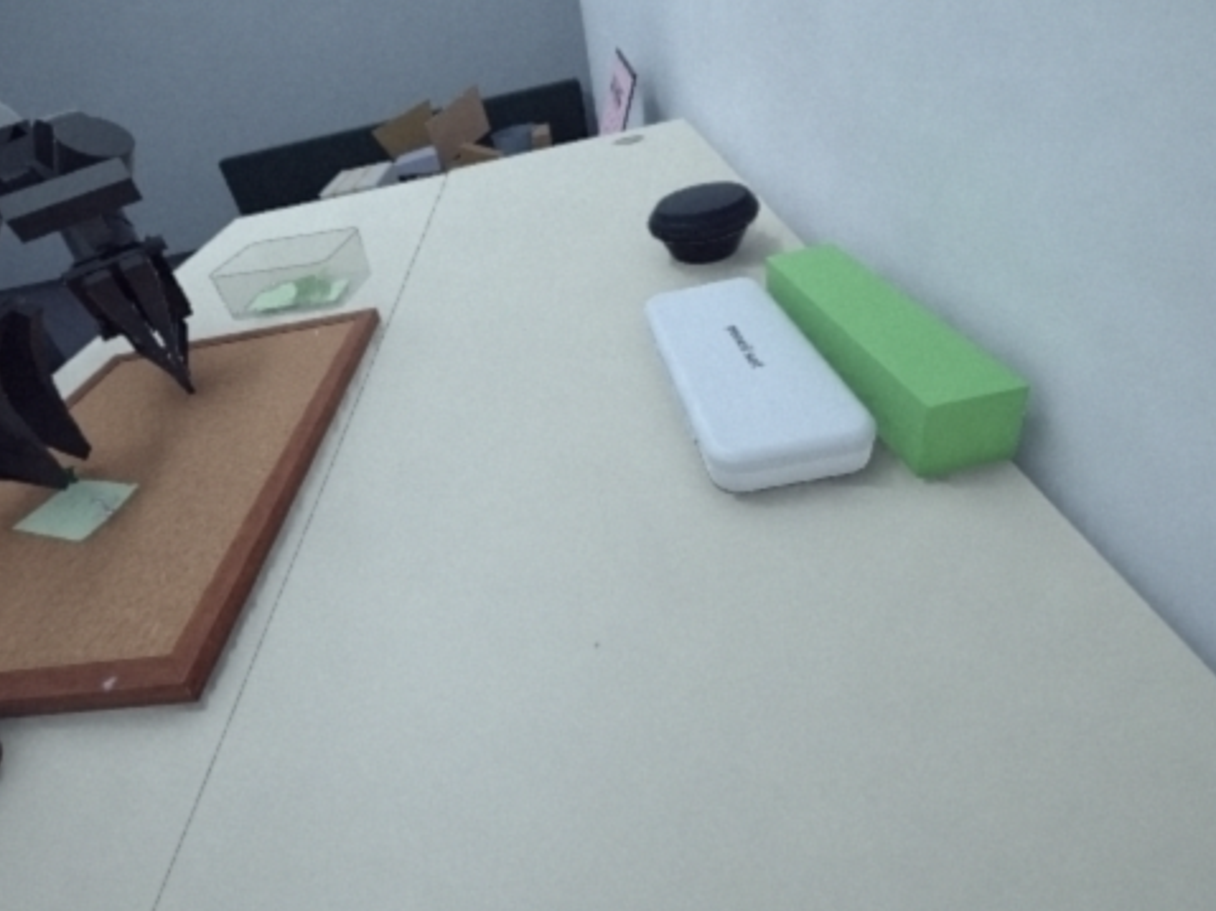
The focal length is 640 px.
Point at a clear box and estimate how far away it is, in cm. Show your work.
Location: (250, 283)
Edges: (216, 287), (368, 264)
Size in pixels = √((368 - 216)² + (287 - 264)²) = 154 px
Physical size ≈ 16.6 cm
Distance from the camera = focal length · physical size / size in pixels = 640 · 16.6 / 154 = 69.0 cm
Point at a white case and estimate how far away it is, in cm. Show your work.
Location: (782, 398)
Edges: (684, 414), (821, 357)
Size in pixels = √((821 - 684)² + (414 - 357)²) = 148 px
Physical size ≈ 9.1 cm
Distance from the camera = focal length · physical size / size in pixels = 640 · 9.1 / 148 = 39.4 cm
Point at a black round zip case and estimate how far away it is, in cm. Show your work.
Location: (698, 227)
Edges: (669, 254), (740, 183)
Size in pixels = √((740 - 669)² + (254 - 183)²) = 100 px
Physical size ≈ 8.9 cm
Distance from the camera = focal length · physical size / size in pixels = 640 · 8.9 / 100 = 57.0 cm
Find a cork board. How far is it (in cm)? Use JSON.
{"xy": [8, 611], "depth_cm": 38.1}
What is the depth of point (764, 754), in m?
0.242
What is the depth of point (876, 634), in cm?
27.1
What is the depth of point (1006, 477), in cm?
32.3
